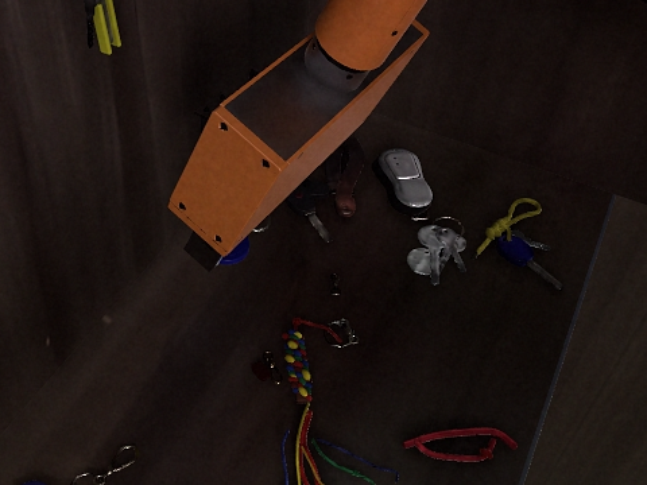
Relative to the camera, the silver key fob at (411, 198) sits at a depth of 76.5 centimeters.
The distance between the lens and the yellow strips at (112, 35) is 48.7 centimeters.
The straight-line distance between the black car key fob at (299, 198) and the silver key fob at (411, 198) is 10.7 centimeters.
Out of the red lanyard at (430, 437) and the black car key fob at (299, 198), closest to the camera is the red lanyard.
